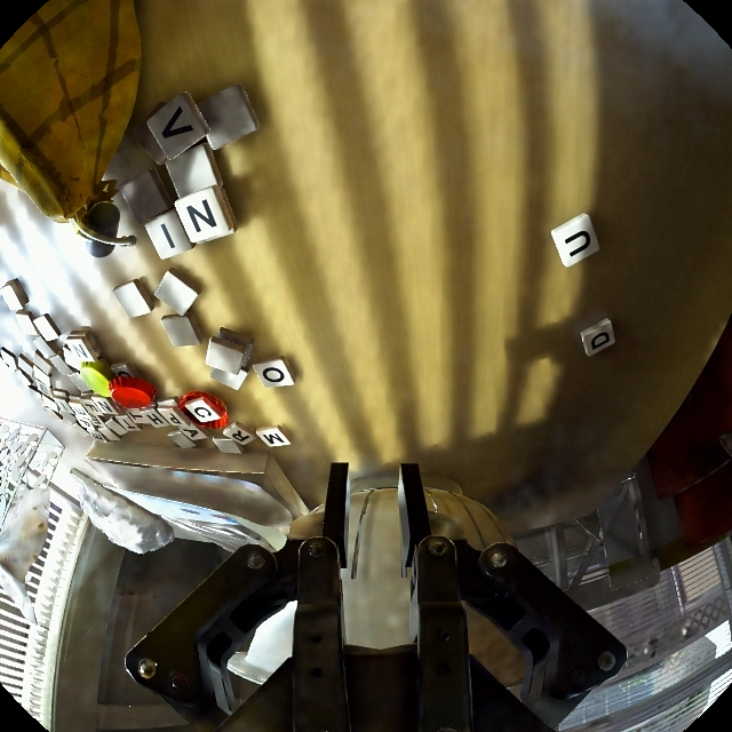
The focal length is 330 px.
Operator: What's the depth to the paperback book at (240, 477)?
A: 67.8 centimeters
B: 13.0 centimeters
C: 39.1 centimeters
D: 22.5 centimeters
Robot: D
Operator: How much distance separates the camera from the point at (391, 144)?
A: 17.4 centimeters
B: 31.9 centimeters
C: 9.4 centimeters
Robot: C
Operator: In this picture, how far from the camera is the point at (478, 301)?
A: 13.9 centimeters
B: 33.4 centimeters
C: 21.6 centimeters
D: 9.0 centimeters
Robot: A
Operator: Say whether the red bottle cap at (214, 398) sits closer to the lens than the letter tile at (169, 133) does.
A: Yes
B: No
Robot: B
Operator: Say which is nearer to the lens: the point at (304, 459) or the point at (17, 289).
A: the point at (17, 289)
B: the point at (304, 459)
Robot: A
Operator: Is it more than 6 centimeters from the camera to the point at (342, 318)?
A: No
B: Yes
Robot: B
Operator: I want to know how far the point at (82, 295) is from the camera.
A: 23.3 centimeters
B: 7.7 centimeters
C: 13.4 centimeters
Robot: C
